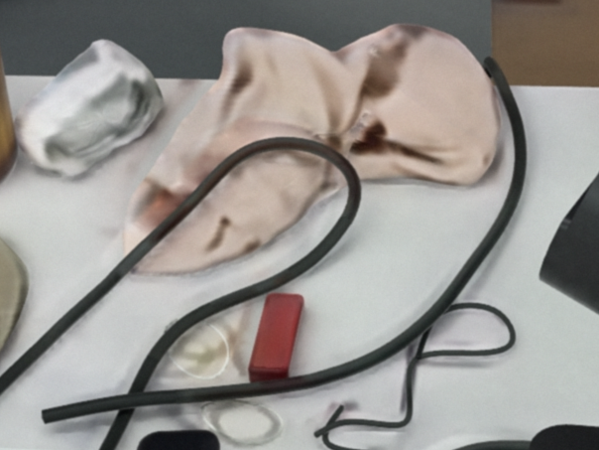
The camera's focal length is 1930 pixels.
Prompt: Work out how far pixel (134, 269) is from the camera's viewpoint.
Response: Approximately 103.3 cm.

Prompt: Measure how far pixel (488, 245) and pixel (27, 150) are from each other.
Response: Approximately 27.3 cm.

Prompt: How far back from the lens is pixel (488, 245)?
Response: Approximately 102.1 cm.

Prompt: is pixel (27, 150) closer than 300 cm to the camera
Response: Yep.

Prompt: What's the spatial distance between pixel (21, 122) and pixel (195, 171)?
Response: Approximately 11.0 cm.

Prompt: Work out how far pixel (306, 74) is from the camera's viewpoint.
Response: Approximately 113.7 cm.

